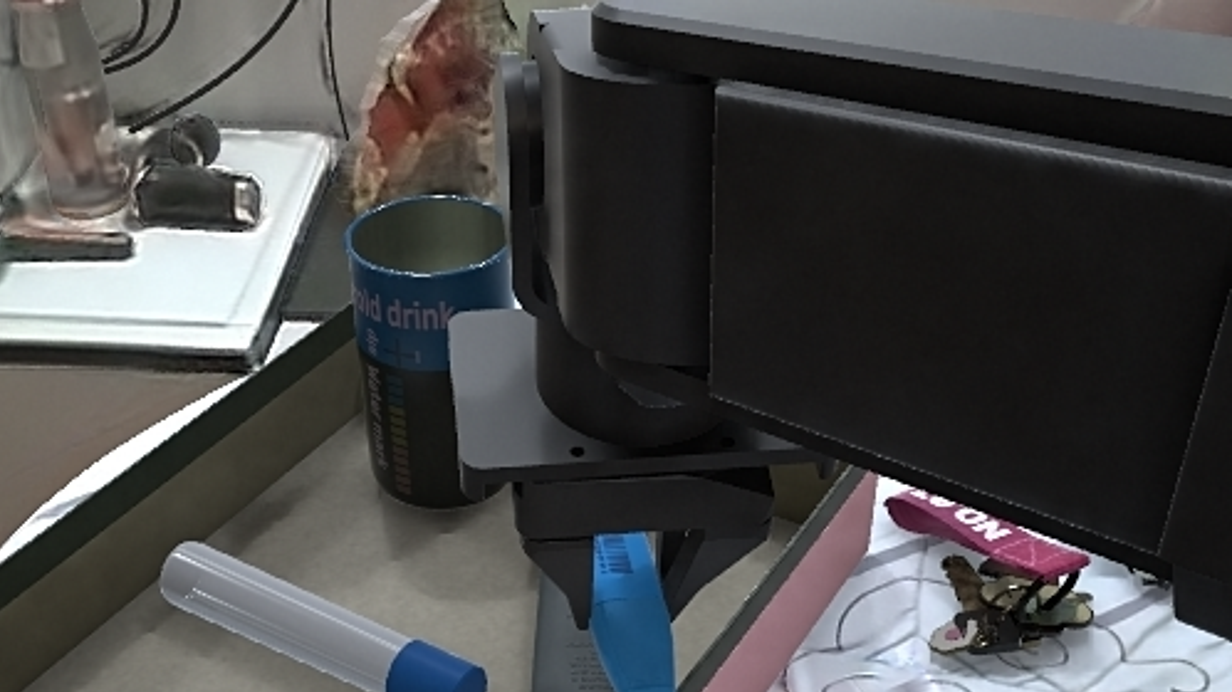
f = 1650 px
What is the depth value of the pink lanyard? About 607 mm
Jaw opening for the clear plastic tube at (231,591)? About 25 mm
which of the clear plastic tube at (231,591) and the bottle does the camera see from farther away The bottle
